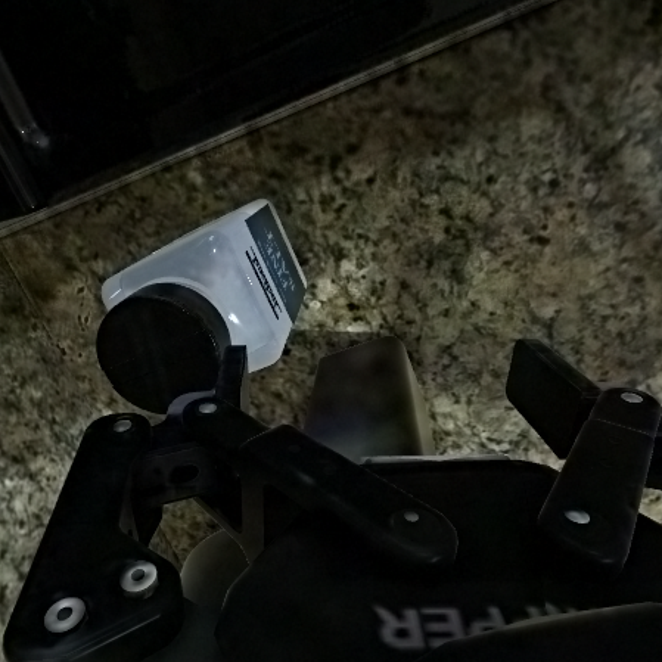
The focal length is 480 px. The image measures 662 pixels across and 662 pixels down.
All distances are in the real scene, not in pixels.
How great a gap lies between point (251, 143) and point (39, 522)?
0.307m

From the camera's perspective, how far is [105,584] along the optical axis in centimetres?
6.4

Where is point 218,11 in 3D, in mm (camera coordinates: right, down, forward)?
(-59, -162, 257)

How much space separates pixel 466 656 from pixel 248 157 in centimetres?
33.0

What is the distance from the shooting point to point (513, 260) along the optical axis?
0.344 meters

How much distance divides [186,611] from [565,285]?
1.107ft

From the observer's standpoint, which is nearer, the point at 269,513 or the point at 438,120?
the point at 269,513

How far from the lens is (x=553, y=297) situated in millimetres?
351

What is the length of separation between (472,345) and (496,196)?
10.3 centimetres

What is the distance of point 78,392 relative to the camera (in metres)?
0.401

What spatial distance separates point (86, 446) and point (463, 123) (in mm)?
296

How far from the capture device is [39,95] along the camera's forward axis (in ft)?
0.901

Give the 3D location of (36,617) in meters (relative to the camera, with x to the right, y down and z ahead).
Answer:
(-0.040, 0.039, 0.058)

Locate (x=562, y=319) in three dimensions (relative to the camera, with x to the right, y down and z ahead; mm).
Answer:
(157, -6, 356)

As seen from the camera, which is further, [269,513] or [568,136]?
[568,136]

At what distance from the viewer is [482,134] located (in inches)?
12.52

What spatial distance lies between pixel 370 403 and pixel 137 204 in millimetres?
219

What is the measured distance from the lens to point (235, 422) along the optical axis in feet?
0.339

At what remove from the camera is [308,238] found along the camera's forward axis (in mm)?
346

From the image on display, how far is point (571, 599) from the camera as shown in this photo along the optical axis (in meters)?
0.069

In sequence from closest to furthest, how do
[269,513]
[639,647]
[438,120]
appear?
1. [639,647]
2. [269,513]
3. [438,120]

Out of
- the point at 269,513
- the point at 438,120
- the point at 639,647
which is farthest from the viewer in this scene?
the point at 438,120
